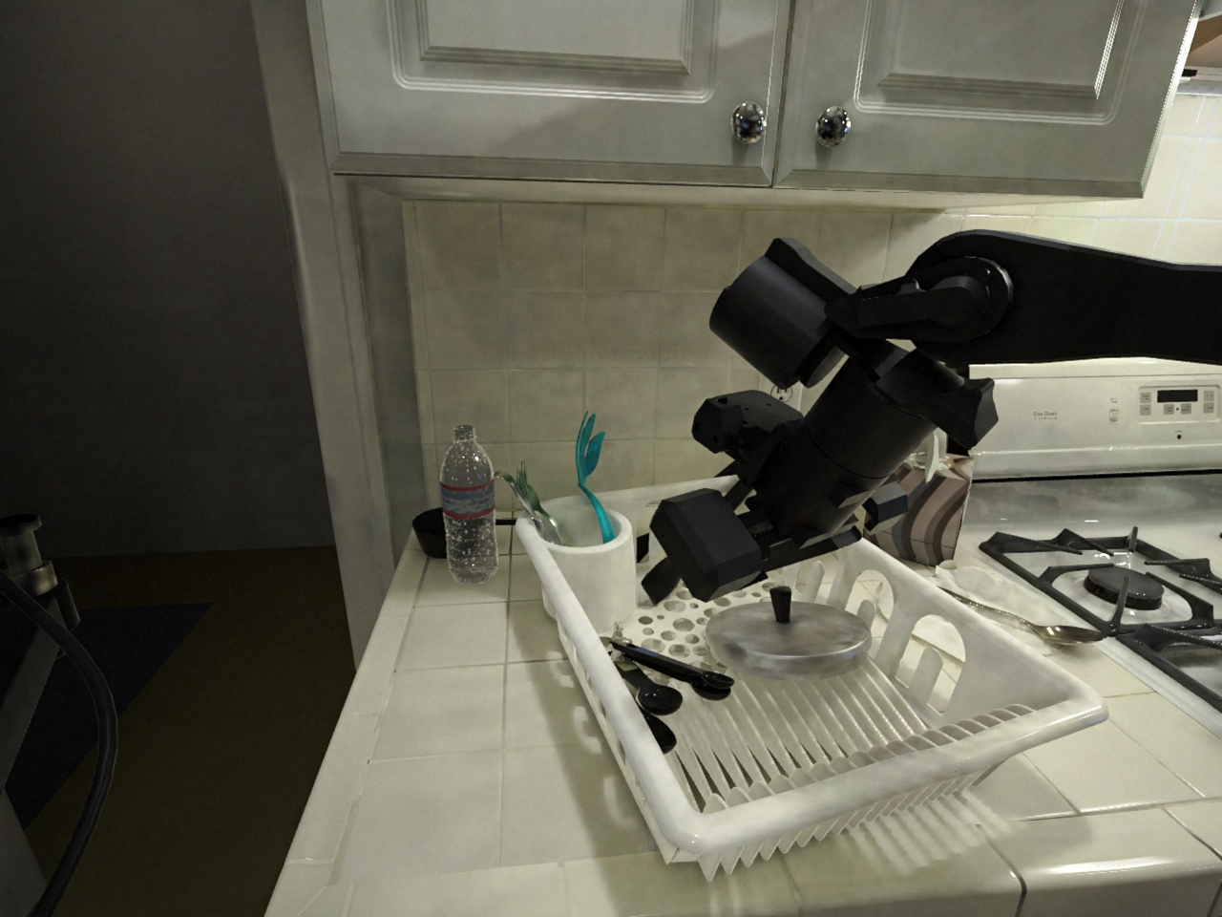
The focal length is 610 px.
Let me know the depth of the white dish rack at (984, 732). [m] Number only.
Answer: 0.397
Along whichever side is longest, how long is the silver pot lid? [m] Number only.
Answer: 0.150
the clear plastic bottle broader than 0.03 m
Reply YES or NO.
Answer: YES
